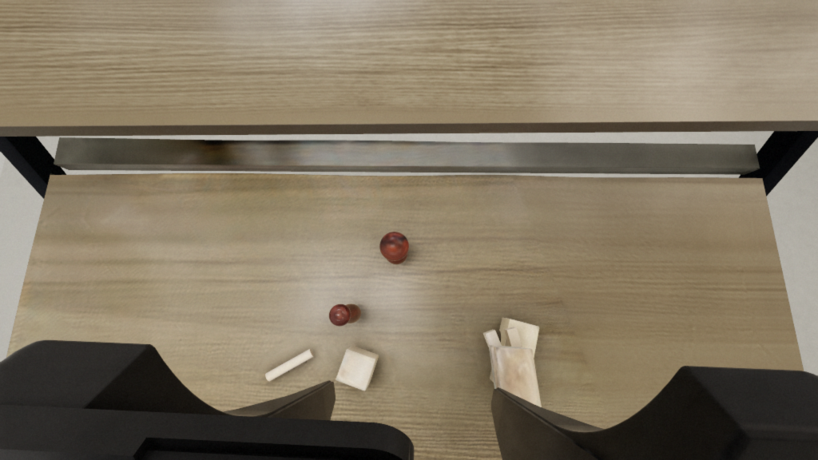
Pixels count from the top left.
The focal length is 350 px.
### Is the gripper going to be short of the light wooden cube @ x=351, y=364 even after moving 2.6 in in the direction it points?
Yes

### Give the along-axis distance from the fingertip plane to the light wooden dowel @ x=294, y=364.
5.4 in

### How far forward of the tool tip is the spot at x=622, y=13, along the tool axis?
9.1 in

### Can you tell me the distance from the gripper's fingers to the spot at x=132, y=231?
15.1 in

### Which direction and how far sideways to align the fingertips with the light wooden dowel @ x=294, y=364?
Left: 4.7 in

